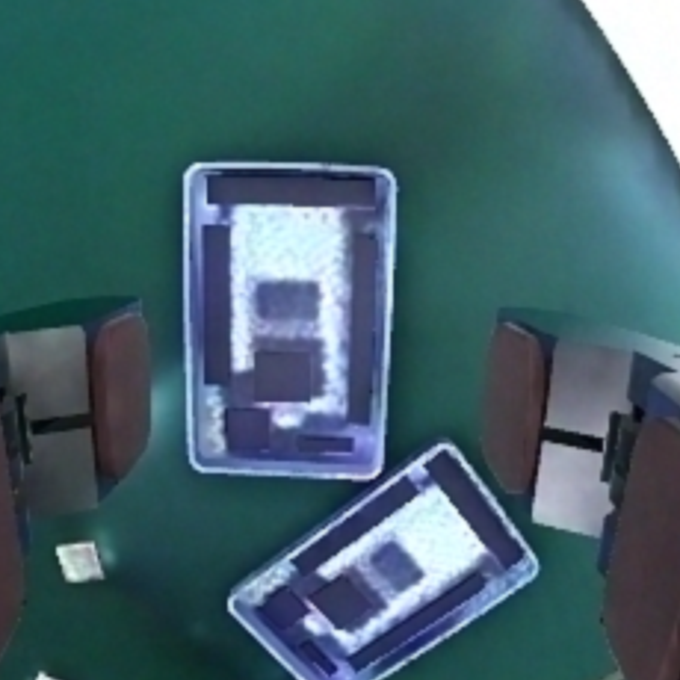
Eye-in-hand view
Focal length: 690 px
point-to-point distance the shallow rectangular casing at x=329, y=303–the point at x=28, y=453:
0.127 m
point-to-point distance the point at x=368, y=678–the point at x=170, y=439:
0.119 m
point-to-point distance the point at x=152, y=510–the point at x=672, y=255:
0.204 m
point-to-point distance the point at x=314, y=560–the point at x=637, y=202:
0.168 m
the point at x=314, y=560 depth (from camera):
0.234 m
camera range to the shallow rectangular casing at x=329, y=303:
0.220 m
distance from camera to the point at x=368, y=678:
0.238 m
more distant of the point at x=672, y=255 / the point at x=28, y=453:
the point at x=672, y=255
